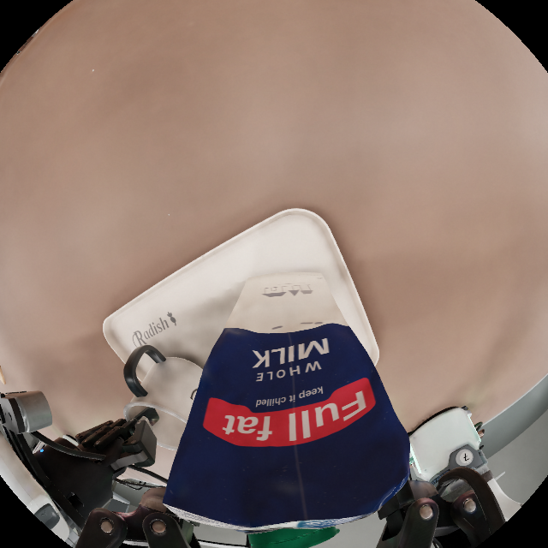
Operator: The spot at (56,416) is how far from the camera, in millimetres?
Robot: 393 mm.
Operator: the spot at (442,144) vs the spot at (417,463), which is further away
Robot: The spot at (417,463).
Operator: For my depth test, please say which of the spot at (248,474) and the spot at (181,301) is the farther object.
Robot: The spot at (181,301).
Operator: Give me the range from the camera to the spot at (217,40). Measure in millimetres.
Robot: 148 mm.
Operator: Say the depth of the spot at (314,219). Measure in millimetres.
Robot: 205 mm.
